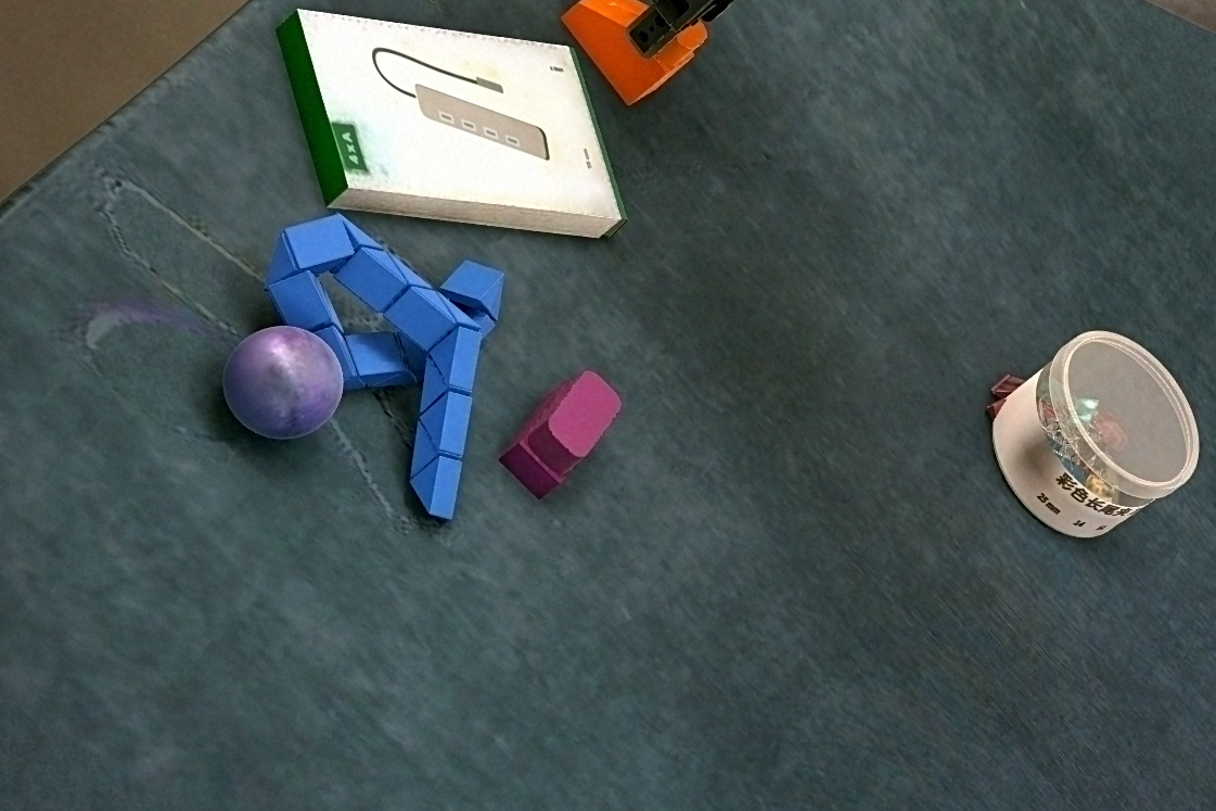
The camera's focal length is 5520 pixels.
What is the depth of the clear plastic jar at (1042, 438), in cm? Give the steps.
Actual size ≈ 11.0 cm
Edge pixels: (1000, 381), (1109, 529)
Size in the image = √((1109 - 1000)² + (529 - 381)²) = 184 px
Depth = focal length × actual size / size in the image = 5520 × 11.0 / 184 = 330.0 cm
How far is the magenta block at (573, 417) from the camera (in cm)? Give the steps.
Actual size ≈ 7.2 cm
Edge pixels: (517, 478), (606, 382)
Size in the image = √((606 - 517)² + (478 - 382)²) = 131 px
Depth = focal length × actual size / size in the image = 5520 × 7.2 / 131 = 303.4 cm
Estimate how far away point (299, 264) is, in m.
2.831
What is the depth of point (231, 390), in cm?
278.7
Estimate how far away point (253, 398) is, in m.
2.781
